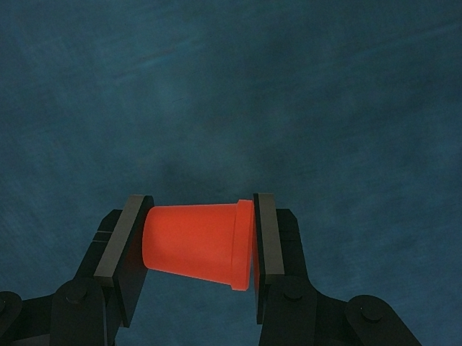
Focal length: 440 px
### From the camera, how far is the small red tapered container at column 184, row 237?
Roughly 13.6 centimetres

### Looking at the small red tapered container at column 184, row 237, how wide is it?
Roughly 2.3 centimetres

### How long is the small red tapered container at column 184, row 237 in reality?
Roughly 3.4 centimetres

